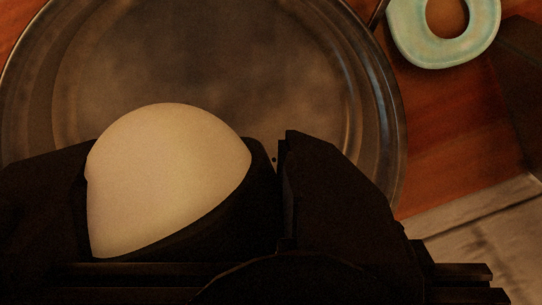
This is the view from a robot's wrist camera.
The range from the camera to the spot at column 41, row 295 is 7.8 cm.
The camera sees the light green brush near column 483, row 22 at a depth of 14.4 cm.
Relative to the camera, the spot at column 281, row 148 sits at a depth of 11.5 cm.
